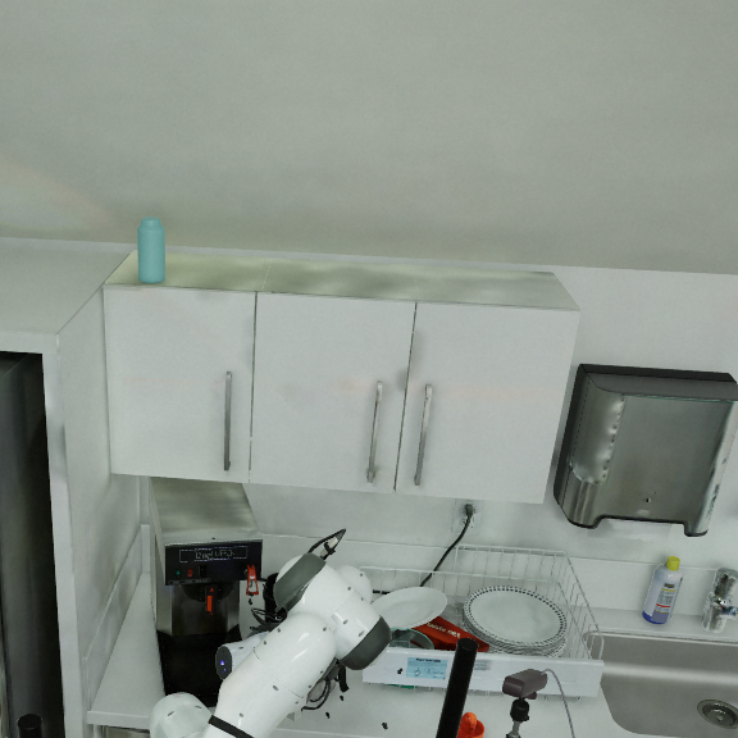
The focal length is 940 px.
Q1. Can you tell how far the cabinet door at (303, 372) is from the camera, in m?
A1. Around 2.08 m.

Q2. Can I get the width of the cabinet door at (303, 372), in m?
A2. Around 0.34 m.

